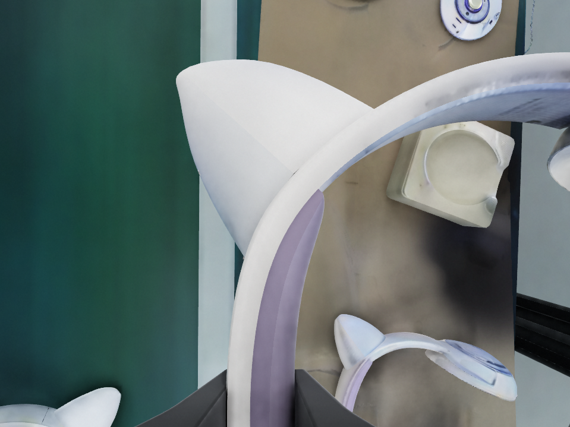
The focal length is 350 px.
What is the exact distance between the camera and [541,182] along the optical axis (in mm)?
1286

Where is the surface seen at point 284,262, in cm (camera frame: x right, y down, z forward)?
(0.0, 1.1, 7.5)

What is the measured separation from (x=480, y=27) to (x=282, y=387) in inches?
18.86

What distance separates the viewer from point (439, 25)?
40.3 centimetres

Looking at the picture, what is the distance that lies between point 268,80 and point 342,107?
0.019 m

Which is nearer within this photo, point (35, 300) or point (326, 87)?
point (326, 87)

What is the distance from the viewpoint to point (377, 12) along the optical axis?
0.387 metres

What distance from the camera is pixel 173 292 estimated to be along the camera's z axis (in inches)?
13.92

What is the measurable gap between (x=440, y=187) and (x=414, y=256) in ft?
0.276

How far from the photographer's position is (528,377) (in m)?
1.296

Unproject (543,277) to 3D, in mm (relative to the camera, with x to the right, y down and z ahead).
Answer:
(951, 234, 1299)

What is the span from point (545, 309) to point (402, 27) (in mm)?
518

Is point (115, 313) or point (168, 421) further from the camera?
point (115, 313)

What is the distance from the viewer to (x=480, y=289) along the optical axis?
16.70 inches

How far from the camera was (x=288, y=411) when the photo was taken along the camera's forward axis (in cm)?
7.9

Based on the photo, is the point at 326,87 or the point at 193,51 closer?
the point at 326,87

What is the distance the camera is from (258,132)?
8.0cm
